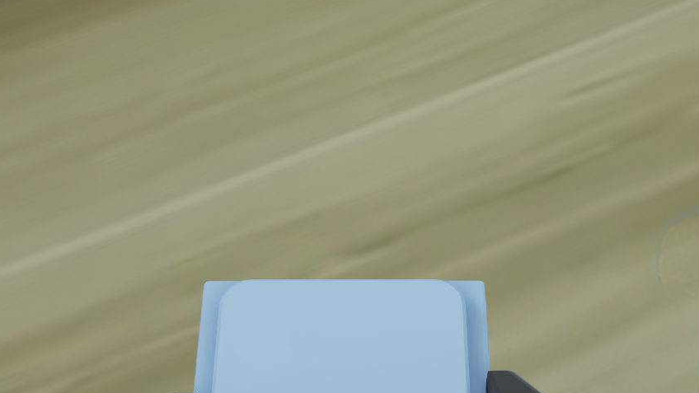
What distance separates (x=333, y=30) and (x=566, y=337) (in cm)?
15.2

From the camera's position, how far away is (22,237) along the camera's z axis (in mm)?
414

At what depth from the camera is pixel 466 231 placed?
1.349 feet

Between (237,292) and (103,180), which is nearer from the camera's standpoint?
(237,292)

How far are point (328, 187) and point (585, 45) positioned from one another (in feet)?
0.377

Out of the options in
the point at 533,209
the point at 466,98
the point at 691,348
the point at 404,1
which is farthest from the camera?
the point at 404,1

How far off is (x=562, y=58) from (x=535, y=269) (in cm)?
9.4

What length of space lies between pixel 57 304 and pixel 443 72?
160mm

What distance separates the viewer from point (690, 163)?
1.396ft

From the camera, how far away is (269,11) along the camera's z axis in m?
0.473

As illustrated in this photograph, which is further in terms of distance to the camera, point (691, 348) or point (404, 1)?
point (404, 1)

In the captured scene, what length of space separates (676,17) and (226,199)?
0.185 meters

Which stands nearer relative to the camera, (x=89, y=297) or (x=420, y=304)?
(x=420, y=304)

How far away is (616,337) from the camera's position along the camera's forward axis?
1.266 ft

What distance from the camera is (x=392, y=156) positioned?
431 millimetres

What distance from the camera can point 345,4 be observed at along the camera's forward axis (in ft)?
1.558

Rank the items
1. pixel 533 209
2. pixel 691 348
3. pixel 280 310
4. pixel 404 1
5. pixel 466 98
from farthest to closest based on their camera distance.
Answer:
pixel 404 1, pixel 466 98, pixel 533 209, pixel 691 348, pixel 280 310

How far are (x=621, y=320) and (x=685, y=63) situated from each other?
0.115 metres

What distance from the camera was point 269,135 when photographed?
0.437 m

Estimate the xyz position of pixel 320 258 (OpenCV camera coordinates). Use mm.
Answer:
(-10, 20, 406)

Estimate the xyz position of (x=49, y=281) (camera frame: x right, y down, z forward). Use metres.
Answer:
(-0.097, 0.027, 0.403)

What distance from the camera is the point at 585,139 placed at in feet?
1.420

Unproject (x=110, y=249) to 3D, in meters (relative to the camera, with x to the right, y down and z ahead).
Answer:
(-0.079, 0.017, 0.410)
